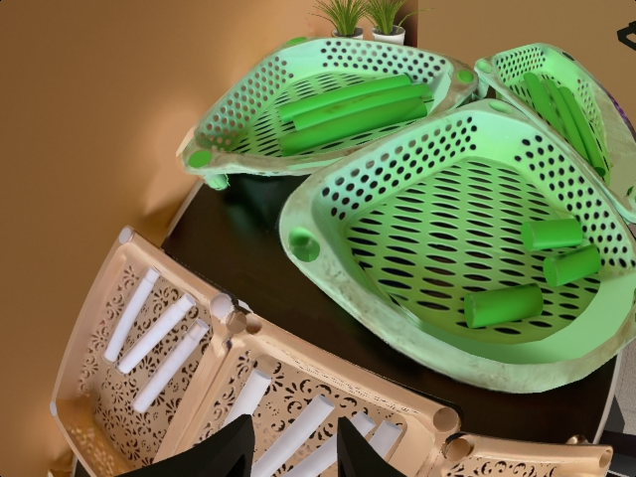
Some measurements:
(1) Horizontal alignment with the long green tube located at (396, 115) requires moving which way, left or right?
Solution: right
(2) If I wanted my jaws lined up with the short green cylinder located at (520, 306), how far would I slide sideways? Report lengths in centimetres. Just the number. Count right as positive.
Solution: 18.3
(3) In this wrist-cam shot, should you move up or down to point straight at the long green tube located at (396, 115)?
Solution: up
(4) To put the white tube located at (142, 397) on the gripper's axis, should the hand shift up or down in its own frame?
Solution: down
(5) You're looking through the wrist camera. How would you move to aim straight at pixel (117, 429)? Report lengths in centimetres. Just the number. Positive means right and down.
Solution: -24.0, 18.2
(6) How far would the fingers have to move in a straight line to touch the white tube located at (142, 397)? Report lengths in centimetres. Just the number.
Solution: 24.5
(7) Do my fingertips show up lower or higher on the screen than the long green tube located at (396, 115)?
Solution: lower
